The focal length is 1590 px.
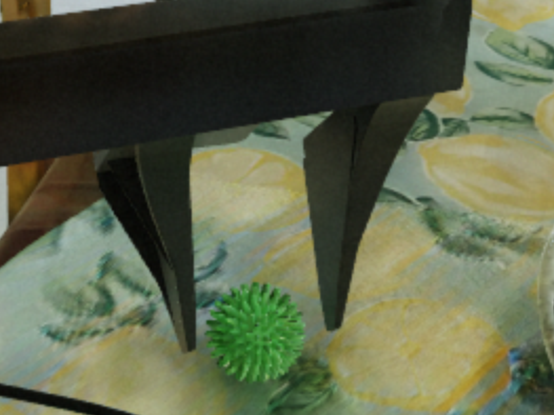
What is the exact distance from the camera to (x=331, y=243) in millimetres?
608

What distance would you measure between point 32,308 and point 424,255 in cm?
17.6

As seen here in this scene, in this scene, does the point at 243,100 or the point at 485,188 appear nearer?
the point at 243,100

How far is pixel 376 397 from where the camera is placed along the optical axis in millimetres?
619

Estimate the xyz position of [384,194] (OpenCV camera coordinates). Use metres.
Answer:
(0.050, -0.006, 0.750)

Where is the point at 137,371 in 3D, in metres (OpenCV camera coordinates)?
(-0.055, 0.064, 0.623)

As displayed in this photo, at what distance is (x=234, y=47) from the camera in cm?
36.5

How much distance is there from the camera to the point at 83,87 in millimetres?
353

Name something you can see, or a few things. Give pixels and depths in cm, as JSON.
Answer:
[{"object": "small green ball", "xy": [272, 321], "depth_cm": 60.1}]

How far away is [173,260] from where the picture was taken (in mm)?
575

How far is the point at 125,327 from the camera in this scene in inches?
25.48

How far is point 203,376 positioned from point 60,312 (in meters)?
0.07

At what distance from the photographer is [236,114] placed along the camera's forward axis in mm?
374

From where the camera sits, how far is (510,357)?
0.65 metres

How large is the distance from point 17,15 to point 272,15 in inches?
38.40

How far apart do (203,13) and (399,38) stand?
4.9 cm
